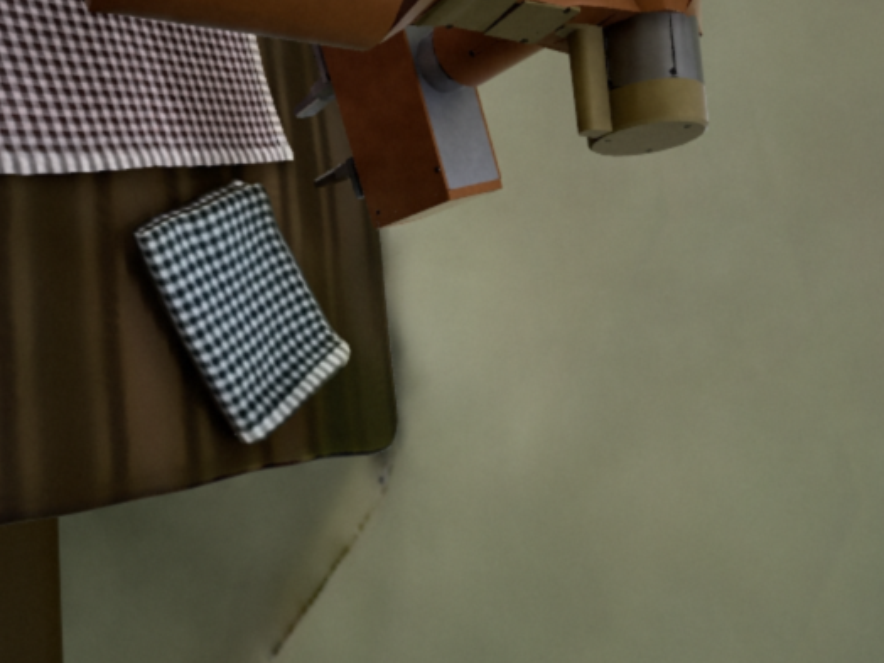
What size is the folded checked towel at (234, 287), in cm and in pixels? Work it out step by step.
True size ≈ 16.4 cm
Endpoints: (188, 199), (298, 408)
Size in pixels = √((298 - 188)² + (408 - 199)²) = 236 px
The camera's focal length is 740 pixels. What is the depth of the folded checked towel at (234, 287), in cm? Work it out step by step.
Distance = focal length × true size / size in pixels = 740 × 16.4 / 236 = 51.4 cm
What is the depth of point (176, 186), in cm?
51.8
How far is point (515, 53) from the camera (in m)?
0.371
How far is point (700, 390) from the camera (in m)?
0.585
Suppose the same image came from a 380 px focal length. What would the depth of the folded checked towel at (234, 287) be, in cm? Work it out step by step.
Distance = focal length × true size / size in pixels = 380 × 16.4 / 236 = 26.4 cm
